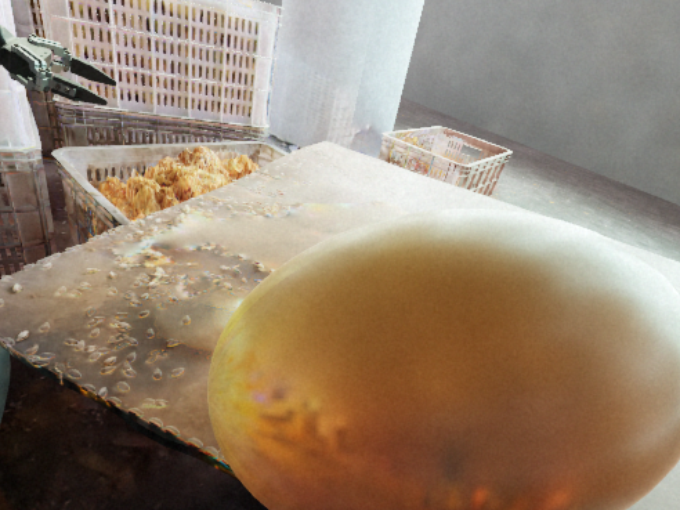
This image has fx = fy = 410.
Prompt: Looking at this photo, is the spot at pixel (311, 353) or the spot at pixel (636, 268) farther from where the picture was taken?
a) the spot at pixel (311, 353) b) the spot at pixel (636, 268)
Response: b

Prompt: The pumpkin @ (549, 434) closer than 37 centimetres to the lens?
a) No b) Yes
Response: b

Prompt: Between the spot at pixel (67, 342) and the spot at pixel (593, 505), which is further from where the shot was taken?
a) the spot at pixel (67, 342) b) the spot at pixel (593, 505)
Response: a

